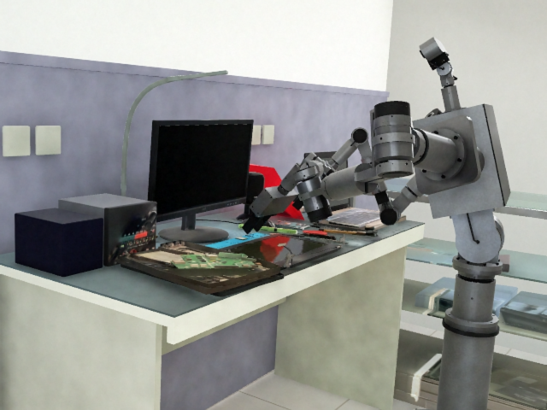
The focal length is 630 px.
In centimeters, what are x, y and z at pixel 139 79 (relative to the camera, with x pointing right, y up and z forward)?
(-42.8, 40.3, 202.4)

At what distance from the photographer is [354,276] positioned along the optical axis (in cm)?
266.6

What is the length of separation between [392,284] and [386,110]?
1420 millimetres

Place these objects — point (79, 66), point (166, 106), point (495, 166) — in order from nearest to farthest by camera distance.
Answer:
point (495, 166) < point (79, 66) < point (166, 106)

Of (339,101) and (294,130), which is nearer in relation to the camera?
(294,130)

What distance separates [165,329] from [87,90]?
856mm

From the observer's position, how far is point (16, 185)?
5.583 feet

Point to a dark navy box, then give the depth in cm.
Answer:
(69,252), 151.0 cm

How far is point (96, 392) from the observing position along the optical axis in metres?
1.467

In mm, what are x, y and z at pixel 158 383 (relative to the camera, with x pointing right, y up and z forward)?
(-249, -387, 1369)

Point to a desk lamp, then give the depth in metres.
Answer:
(179, 78), 1.820 metres

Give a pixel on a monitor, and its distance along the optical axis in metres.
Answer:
[195, 155], 1.925 metres

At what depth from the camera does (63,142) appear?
1.811 meters

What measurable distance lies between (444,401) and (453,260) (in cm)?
37.7

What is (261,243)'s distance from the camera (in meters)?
1.939

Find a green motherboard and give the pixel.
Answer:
[191,263]

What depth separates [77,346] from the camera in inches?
58.55

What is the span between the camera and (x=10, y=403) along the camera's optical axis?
1663 mm

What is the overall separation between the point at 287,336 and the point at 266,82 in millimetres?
1146

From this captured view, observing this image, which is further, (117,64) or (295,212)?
(295,212)

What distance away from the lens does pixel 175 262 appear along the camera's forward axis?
1518 millimetres
